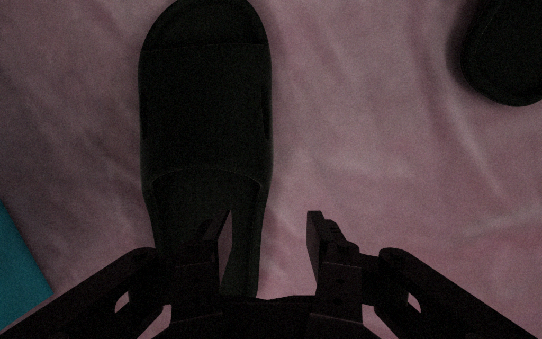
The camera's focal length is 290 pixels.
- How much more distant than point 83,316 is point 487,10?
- 140 millimeters.
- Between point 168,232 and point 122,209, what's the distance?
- 51 millimeters.
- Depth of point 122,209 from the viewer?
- 264 millimeters.
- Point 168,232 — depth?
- 256 millimeters.
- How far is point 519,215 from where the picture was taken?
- 266 millimeters.
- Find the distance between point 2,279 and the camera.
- 237 millimeters.
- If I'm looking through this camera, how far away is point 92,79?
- 247 millimeters.
